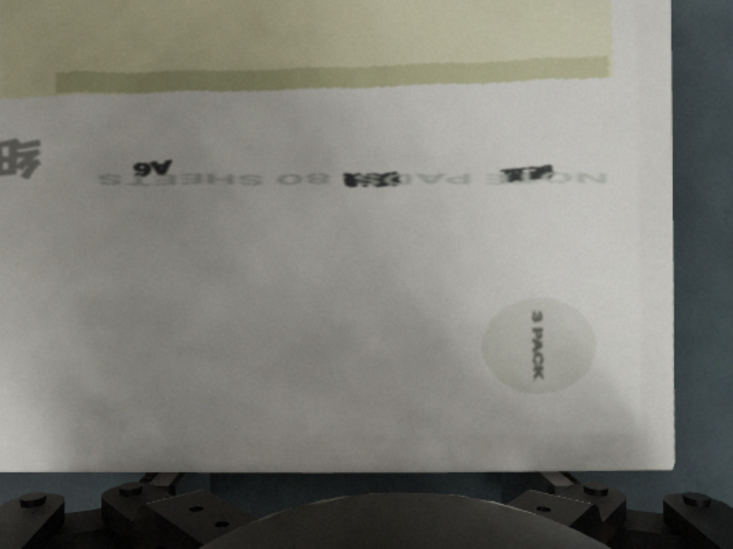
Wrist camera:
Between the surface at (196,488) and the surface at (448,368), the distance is 7 cm.
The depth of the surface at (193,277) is 14 cm.
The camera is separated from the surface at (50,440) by 14 cm.
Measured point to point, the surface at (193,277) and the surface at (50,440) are 5 cm apart.
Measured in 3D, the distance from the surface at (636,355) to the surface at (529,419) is 3 cm.
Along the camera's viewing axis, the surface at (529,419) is 15 cm out.
